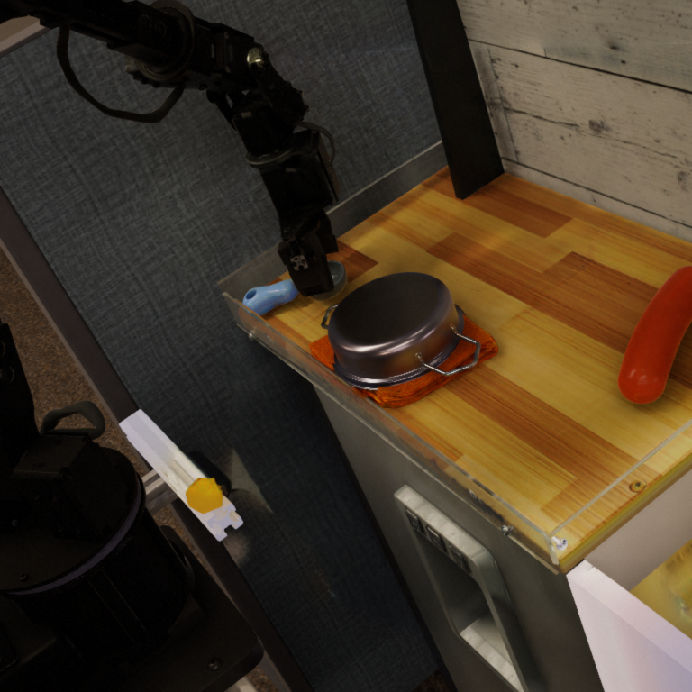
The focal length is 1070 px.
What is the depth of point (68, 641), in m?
0.556
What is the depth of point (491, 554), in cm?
71.8
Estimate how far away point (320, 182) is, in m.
0.761
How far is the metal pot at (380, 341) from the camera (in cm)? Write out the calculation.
Physical size ≈ 9.5 cm
Opposite edges: (333, 350), (463, 311)
Size in the image = √((463 - 333)² + (350 - 311)²) = 136 px
Distance from the camera = focal length · physical size / size in the image = 1070 · 9.5 / 136 = 74.7 cm
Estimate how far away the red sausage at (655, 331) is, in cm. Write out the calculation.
Physical size ≈ 2.7 cm
Opposite edges: (637, 324), (680, 341)
Size in the image = √((680 - 637)² + (341 - 324)²) = 46 px
Distance from the camera = focal length · physical size / size in the image = 1070 · 2.7 / 46 = 62.8 cm
